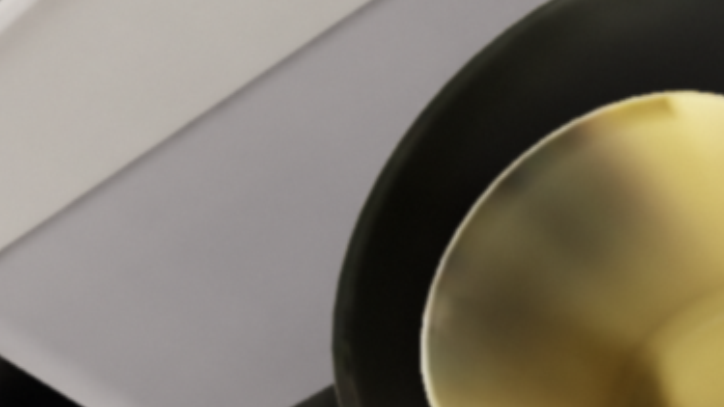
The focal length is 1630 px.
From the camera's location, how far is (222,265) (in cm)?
83.2

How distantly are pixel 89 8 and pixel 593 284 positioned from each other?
0.327 metres

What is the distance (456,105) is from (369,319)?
0.225 feet

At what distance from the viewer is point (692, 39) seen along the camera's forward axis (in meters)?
0.473

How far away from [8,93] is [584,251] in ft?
1.191

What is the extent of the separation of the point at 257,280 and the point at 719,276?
0.415 metres

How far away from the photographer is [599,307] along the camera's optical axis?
45.8cm

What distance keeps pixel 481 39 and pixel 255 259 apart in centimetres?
17.2

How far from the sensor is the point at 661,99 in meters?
0.413

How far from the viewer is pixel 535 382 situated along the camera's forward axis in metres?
0.443

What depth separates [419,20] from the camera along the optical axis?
2.423 ft

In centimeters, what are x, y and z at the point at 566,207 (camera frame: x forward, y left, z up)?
(44.0, -5.6, -0.1)

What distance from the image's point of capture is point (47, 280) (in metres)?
0.822

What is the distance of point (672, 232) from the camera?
1.473ft

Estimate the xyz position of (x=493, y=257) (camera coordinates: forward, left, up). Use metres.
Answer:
(0.436, -0.035, -0.015)

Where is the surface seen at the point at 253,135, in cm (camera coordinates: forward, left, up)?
(77.3, 5.1, 3.2)

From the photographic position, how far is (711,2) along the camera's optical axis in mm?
457
